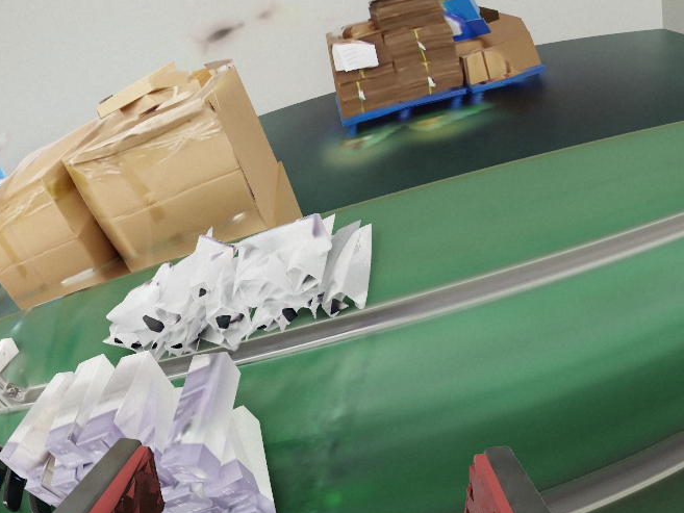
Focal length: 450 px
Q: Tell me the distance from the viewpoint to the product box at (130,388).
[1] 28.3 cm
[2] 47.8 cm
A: [2]
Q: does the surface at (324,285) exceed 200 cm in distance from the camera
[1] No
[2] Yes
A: [1]
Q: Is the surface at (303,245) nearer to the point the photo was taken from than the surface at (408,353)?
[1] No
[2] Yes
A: [1]
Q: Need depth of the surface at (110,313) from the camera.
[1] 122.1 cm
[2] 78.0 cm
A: [2]
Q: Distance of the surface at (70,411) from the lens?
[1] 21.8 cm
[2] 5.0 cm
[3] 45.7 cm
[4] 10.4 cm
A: [3]
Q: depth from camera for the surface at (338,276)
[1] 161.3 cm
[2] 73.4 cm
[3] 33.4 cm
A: [2]
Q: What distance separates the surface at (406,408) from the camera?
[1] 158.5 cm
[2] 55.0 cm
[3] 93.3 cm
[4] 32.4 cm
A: [2]
